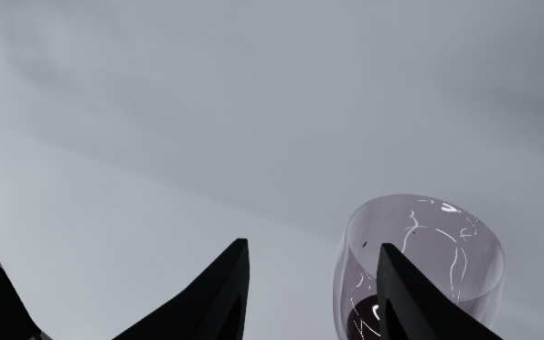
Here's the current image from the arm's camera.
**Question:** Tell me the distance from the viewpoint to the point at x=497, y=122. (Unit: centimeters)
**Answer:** Approximately 18.5 cm.

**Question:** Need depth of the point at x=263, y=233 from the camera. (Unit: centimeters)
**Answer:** About 33.2 cm.

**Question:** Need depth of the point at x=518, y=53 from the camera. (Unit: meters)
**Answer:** 0.169 m from the camera.

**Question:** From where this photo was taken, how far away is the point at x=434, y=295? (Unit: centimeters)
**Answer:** About 8.0 cm from the camera.

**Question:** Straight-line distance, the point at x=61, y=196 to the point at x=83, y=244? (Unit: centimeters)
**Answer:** It comes to 8.0 cm.

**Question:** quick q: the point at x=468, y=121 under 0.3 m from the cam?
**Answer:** Yes.

